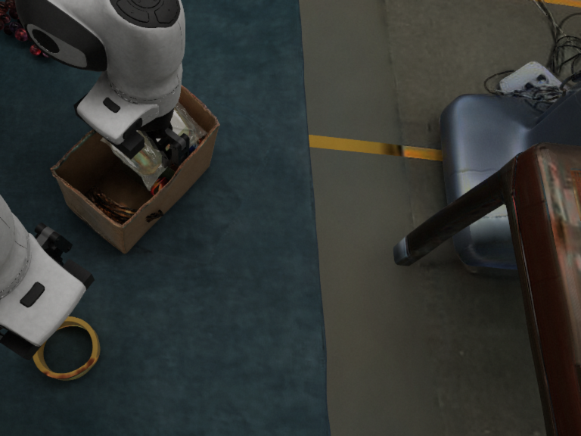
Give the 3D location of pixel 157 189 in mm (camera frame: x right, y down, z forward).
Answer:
(-228, -49, 959)

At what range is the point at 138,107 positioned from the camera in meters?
0.663

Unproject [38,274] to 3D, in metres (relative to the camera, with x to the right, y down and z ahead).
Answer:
(-0.213, 0.048, 0.472)

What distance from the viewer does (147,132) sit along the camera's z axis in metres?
0.770

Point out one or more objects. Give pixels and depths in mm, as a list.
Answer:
- yellow tape roll [39, 356]: 831 mm

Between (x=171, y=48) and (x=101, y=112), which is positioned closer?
(x=171, y=48)

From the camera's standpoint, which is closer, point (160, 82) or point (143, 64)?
point (143, 64)

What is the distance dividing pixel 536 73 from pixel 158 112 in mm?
1952

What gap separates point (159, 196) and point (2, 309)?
39.9cm

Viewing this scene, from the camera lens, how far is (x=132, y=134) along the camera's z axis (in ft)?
2.258

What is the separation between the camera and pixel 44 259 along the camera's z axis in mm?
476

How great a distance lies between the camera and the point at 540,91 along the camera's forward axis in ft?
7.158

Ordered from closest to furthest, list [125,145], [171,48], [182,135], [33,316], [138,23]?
[33,316] < [138,23] < [171,48] < [125,145] < [182,135]

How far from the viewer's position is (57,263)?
0.481m

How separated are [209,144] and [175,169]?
129mm

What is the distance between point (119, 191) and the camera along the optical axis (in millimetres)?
970

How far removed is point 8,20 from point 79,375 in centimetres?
63.6

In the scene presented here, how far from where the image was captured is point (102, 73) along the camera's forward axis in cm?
66.6
